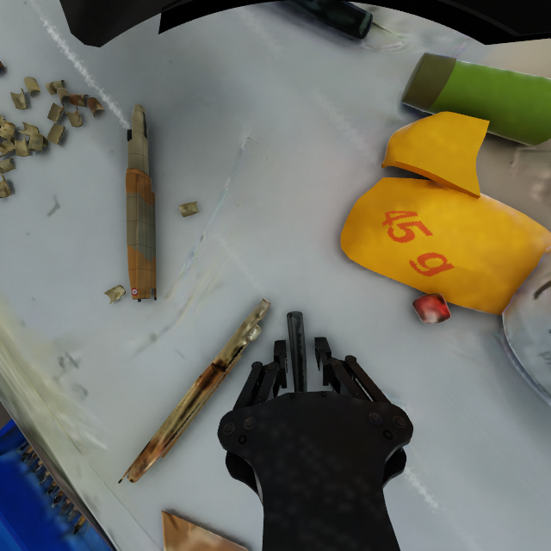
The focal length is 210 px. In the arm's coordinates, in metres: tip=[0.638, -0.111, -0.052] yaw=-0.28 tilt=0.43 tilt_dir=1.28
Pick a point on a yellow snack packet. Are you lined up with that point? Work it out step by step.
Yellow snack packet: at (457, 244)
Spot straight below the gripper: (299, 343)
Error right in the picture ≈ 0.114 m
Error up in the picture ≈ 0.066 m
Picture right, in the arm's axes = (cos(yaw), sin(yaw)) = (cos(-0.28), sin(-0.28)) = (0.961, -0.276)
Picture up, in the arm's axes = (-sin(yaw), cos(yaw)) = (0.276, 0.961)
Move = error right × picture right + error up × picture up = 0.114 × (0.961, -0.276) + 0.066 × (0.276, 0.961) = (0.128, 0.032) m
Target = tip + move = (0.638, -0.111) + (0.128, 0.032) = (0.766, -0.079) m
Distance to move = √(0.128² + 0.032²) = 0.132 m
Lined up (within 0.02 m)? 0.132 ≥ 0.02, so no
